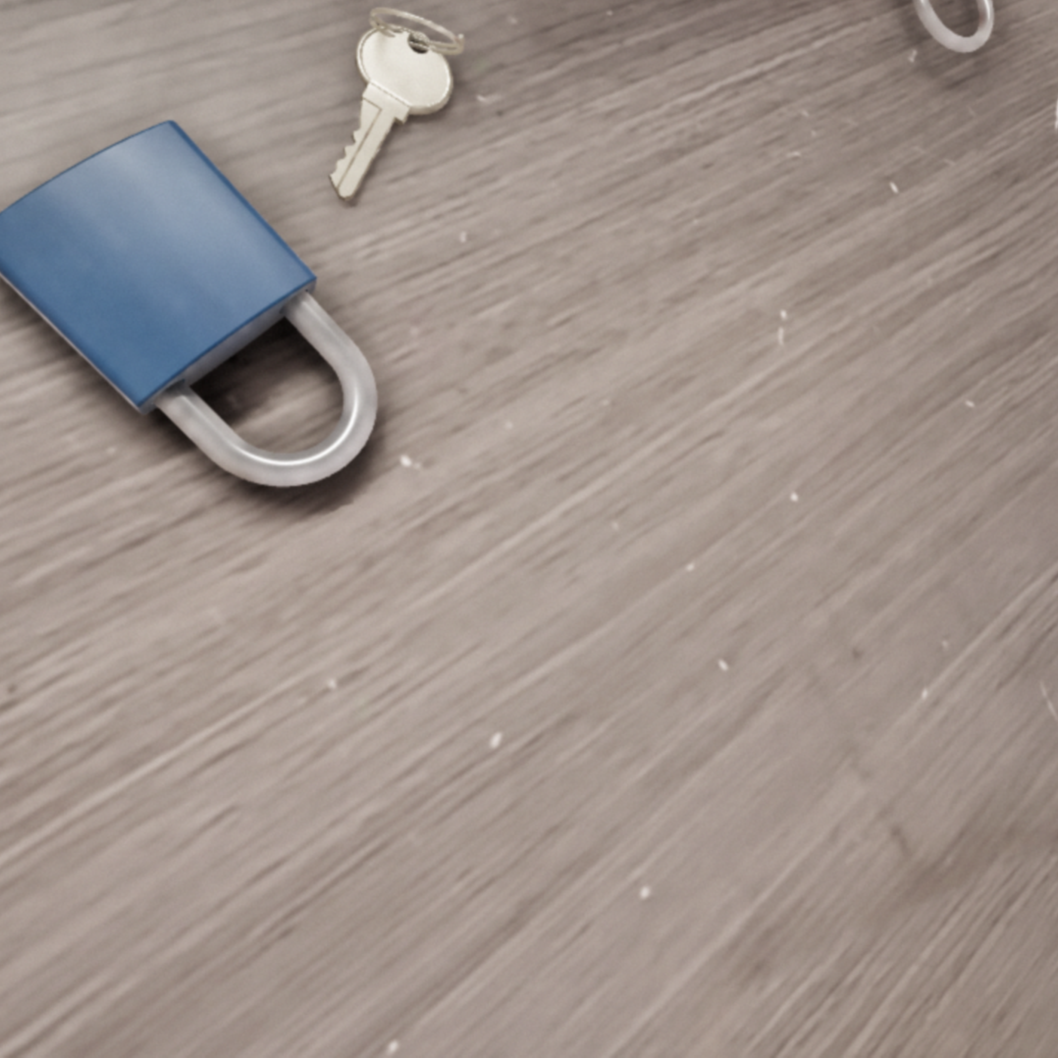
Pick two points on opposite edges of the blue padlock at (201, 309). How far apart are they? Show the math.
Actual size ~ 3.7 cm
Edges: (115, 389), (280, 237)
Size in pixels = sqrt((280 - 115)**2 + (389 - 237)**2) = 224 px
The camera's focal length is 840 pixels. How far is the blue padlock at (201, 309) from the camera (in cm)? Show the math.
Distance from the camera = focal length * actual size / size in pixels = 840 * 3.7 / 224 = 13.9 cm
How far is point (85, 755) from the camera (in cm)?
13.7
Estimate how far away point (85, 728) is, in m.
0.137
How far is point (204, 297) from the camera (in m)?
0.139
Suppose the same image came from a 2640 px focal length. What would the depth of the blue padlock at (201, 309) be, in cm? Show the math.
Distance from the camera = focal length * actual size / size in pixels = 2640 * 3.7 / 224 = 43.6 cm
